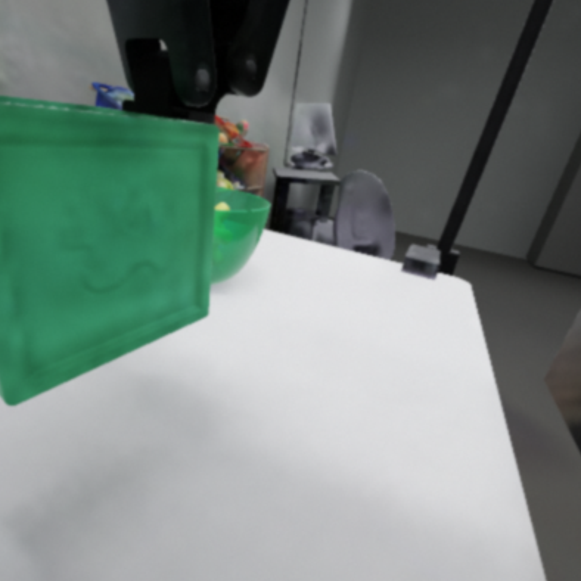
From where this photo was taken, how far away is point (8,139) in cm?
Approx. 5.0cm.
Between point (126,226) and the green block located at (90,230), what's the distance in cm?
Approx. 0.8cm.
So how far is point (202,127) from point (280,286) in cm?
Approx. 29.6cm.
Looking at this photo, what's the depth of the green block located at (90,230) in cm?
Approx. 6.6cm.
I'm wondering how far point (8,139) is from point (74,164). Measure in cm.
Approx. 1.1cm.
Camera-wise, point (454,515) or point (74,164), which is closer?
Point (74,164).
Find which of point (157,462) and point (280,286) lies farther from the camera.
Point (280,286).
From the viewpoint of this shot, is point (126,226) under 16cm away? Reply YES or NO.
YES.
